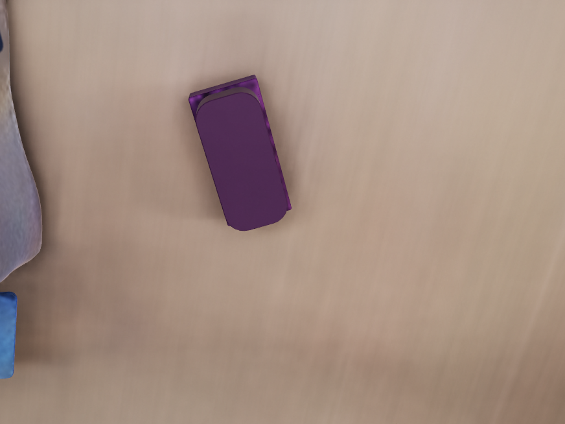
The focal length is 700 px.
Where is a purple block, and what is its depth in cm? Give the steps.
Location: (258, 185)
Edges: (221, 84), (262, 226)
Size in the image = √((262 - 221)² + (226 - 84)²) = 148 px
Actual size ≈ 6.5 cm
Distance from the camera = focal length · actual size / size in the image = 700 · 6.5 / 148 = 30.7 cm
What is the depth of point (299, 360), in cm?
37.5
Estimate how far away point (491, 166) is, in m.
0.343
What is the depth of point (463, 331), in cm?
37.5
